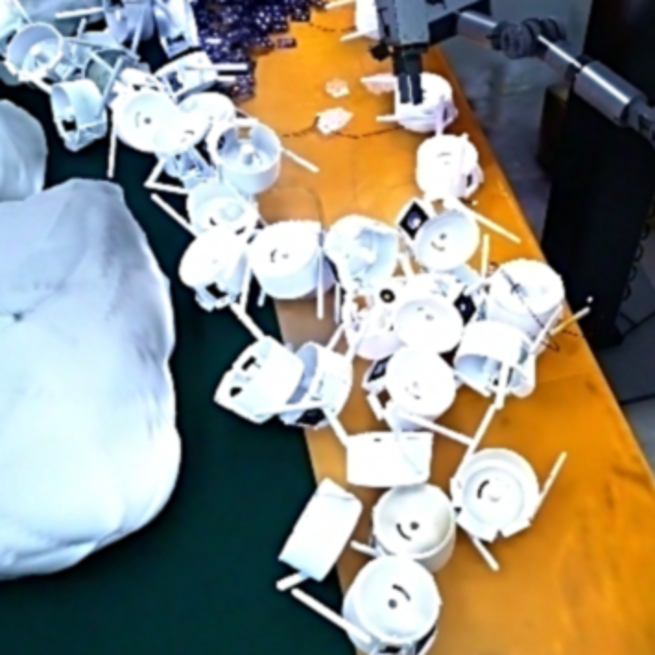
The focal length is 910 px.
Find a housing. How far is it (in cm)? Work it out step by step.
Position in the image: (233, 170)
Edges: (228, 188), (276, 137)
Size in pixels = sqrt((276 - 228)^2 + (188 - 137)^2) = 70 px
Actual size ≈ 10.8 cm
Depth = focal length * actual size / size in pixels = 910 * 10.8 / 70 = 140.4 cm
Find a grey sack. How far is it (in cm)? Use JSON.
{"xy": [13, 358], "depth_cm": 108.4}
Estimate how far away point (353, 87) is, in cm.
163.7
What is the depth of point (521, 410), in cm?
121.0
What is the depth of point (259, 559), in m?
1.072
